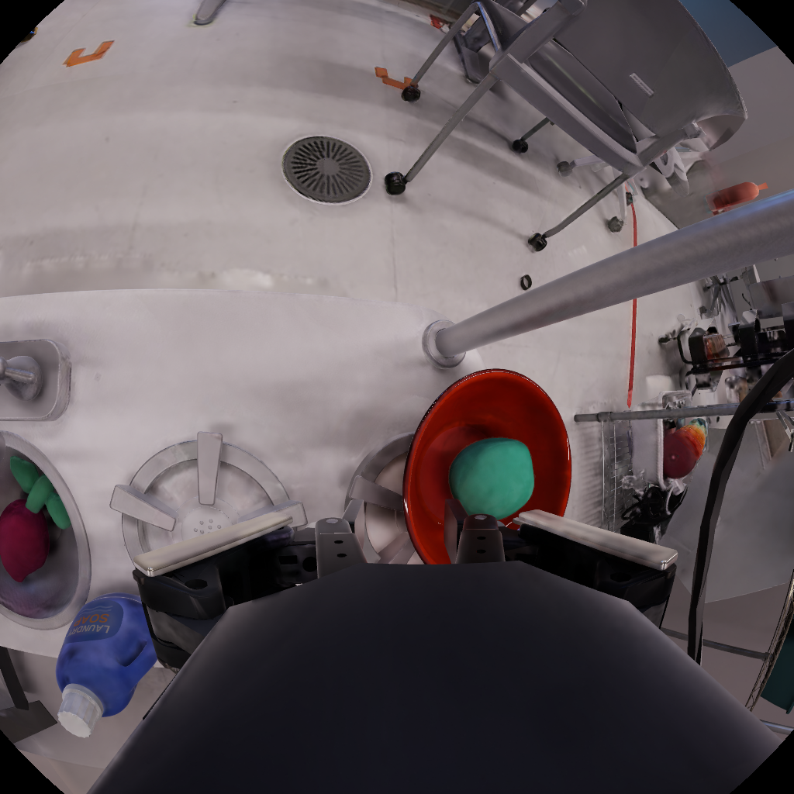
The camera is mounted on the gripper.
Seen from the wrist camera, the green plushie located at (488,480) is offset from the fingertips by 0.058 metres to the right.
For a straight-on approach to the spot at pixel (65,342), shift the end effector 0.248 metres to the left and 0.100 metres up.
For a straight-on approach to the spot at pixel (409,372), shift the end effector 0.007 metres to the right and 0.084 metres up.
